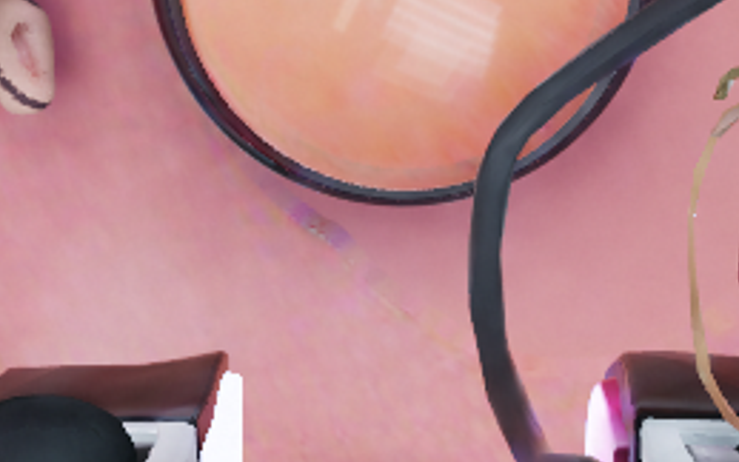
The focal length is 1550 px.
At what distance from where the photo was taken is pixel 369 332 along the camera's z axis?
0.294 metres

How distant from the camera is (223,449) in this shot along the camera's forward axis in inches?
6.91

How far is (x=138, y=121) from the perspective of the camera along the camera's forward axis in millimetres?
284

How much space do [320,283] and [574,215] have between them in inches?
1.94

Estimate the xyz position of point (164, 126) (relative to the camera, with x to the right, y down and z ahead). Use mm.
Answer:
(-38, -19, 284)

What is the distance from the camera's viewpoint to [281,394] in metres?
0.297

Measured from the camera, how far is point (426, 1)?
0.234m

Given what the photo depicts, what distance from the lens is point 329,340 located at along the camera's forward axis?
0.294 m

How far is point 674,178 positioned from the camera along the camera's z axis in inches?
11.19

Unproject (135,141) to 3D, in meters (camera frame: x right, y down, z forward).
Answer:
(-0.043, -0.016, 0.285)

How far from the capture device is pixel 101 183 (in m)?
0.287

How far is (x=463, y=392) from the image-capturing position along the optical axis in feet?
0.973

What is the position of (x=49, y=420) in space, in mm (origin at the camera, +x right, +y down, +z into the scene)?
(-26, 15, 125)
